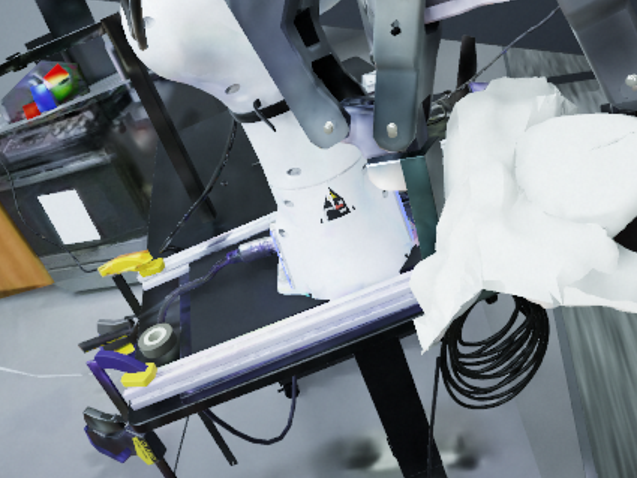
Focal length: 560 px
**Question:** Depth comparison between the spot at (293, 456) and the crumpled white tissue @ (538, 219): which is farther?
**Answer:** spot at (293, 456)

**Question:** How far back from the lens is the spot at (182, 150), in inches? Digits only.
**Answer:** 35.6

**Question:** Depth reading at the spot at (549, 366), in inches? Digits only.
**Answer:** 63.8

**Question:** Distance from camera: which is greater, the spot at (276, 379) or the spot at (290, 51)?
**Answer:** spot at (276, 379)

